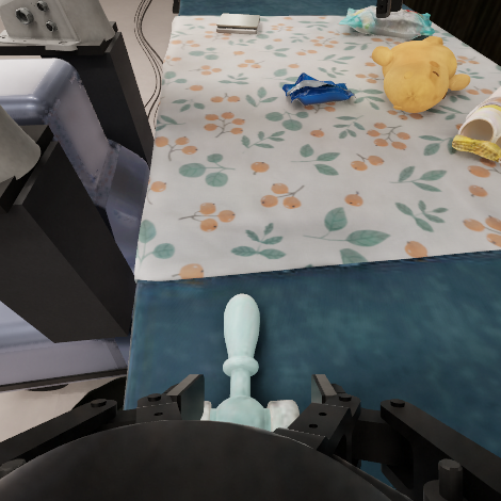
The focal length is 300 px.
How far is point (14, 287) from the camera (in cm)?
46.0
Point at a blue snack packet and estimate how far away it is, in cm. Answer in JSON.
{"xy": [321, 90], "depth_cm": 50.7}
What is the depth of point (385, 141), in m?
0.457
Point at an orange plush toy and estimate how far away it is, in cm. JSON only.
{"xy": [410, 63], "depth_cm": 50.1}
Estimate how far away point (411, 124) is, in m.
0.492
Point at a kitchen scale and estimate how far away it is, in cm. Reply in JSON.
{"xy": [228, 22], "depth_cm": 73.3}
